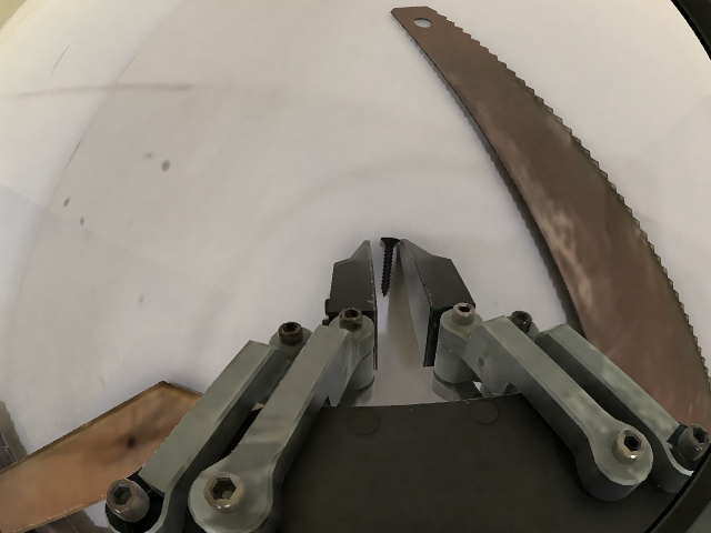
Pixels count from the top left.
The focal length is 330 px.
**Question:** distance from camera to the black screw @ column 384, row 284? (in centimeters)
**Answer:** 13 cm

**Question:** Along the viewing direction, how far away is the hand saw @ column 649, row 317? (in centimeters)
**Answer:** 12 cm

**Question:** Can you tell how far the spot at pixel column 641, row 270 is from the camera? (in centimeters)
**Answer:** 12 cm

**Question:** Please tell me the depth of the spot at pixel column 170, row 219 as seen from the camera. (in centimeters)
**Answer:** 14 cm

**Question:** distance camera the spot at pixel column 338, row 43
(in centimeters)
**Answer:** 17 cm

